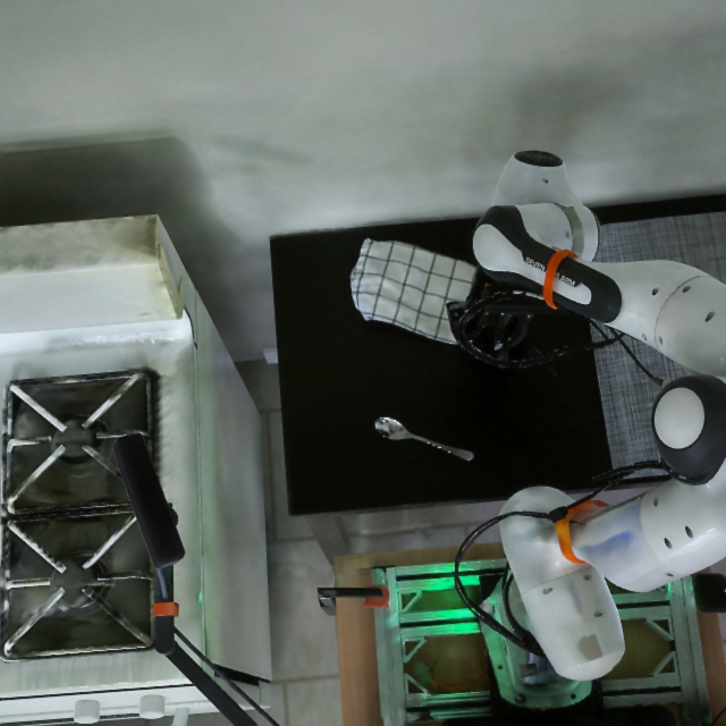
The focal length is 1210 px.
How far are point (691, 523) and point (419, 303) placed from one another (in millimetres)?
818

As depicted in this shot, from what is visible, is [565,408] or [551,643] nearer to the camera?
[551,643]

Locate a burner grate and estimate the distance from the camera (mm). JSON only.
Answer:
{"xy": [11, 442], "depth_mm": 1857}

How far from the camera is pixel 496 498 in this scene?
2011mm

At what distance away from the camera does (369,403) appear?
2.056 meters

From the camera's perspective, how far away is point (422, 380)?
206.3 cm

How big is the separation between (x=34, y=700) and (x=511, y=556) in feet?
2.511

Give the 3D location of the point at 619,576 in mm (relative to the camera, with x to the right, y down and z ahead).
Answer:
(309, 257, 1452)

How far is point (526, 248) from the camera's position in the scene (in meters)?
1.546

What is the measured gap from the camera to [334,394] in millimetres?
2063

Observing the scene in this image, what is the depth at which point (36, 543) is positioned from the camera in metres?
1.809

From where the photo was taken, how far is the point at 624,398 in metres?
2.027

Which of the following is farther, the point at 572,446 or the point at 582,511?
the point at 572,446

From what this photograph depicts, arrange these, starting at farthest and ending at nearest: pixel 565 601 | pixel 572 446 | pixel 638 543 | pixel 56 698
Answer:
pixel 572 446 → pixel 56 698 → pixel 565 601 → pixel 638 543

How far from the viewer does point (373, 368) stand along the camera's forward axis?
2.074 meters

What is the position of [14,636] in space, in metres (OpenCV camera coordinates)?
(-0.511, 0.401, 1.769)

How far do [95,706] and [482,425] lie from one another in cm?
76.2

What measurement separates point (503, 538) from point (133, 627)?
570 mm

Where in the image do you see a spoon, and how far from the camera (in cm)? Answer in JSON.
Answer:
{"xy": [390, 432], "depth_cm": 203.6}
